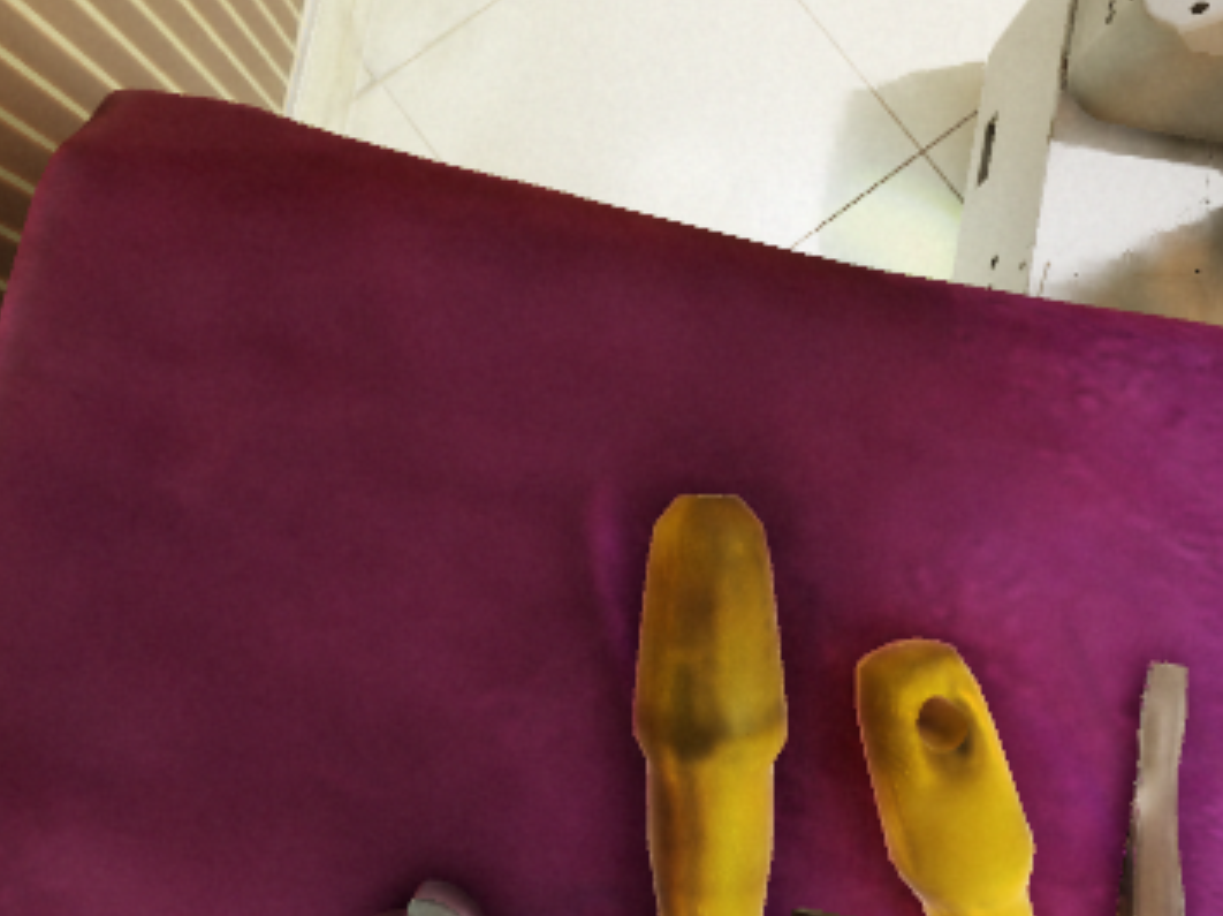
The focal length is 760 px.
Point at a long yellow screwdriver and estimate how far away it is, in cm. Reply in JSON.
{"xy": [730, 751], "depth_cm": 11.9}
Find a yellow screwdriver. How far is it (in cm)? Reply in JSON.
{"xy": [969, 845], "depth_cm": 12.3}
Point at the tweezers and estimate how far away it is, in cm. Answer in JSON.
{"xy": [1145, 914], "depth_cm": 13.6}
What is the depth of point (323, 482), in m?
0.150
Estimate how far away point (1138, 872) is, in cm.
13.8
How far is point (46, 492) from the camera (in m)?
0.150
